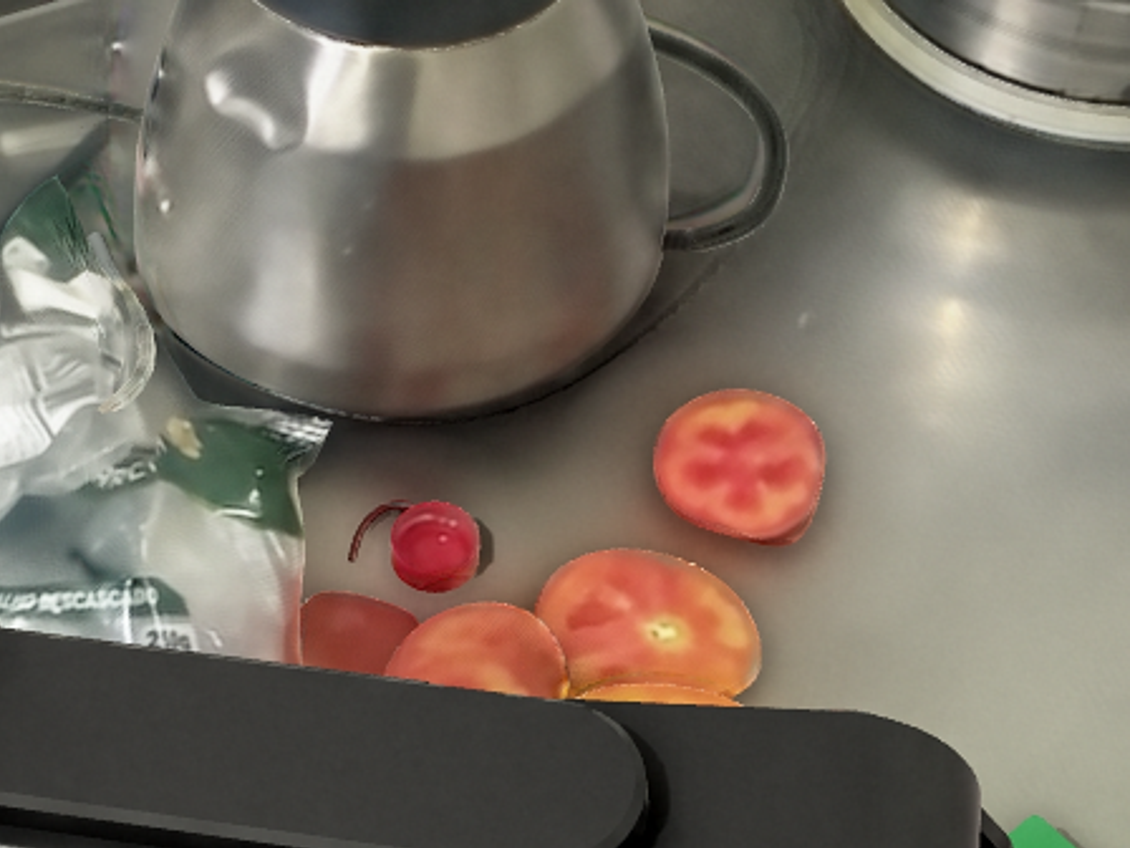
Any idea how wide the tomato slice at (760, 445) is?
about 0.057 meters
